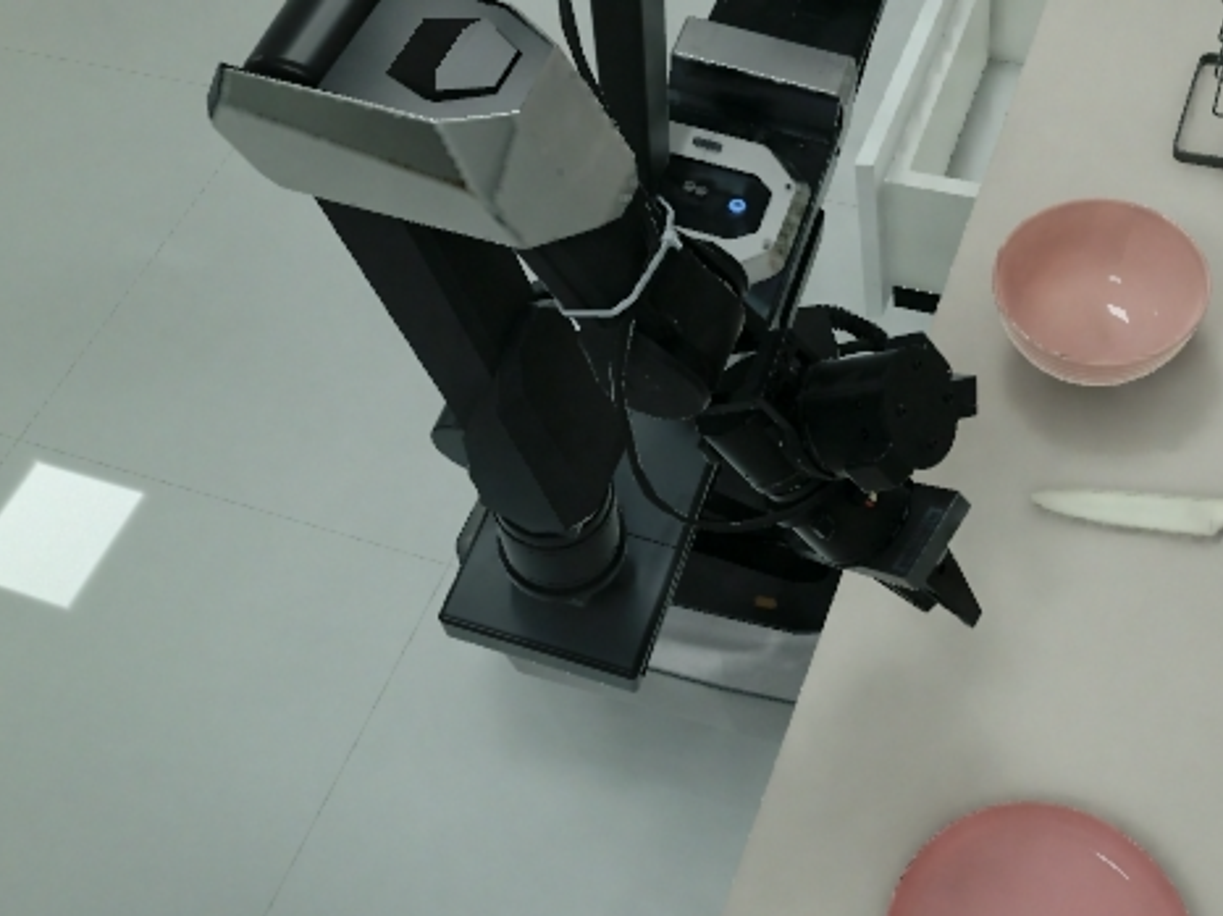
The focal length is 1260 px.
### From this photo, how wide is the pink bowl at [1066, 276] (m)?
0.150

### Depth to the pink bowl at [1066, 276], please. [m]
0.934

### What is the distance between the pink bowl at [1066, 276] and the white knife at [1098, 505], measured point to point (m)?
0.188

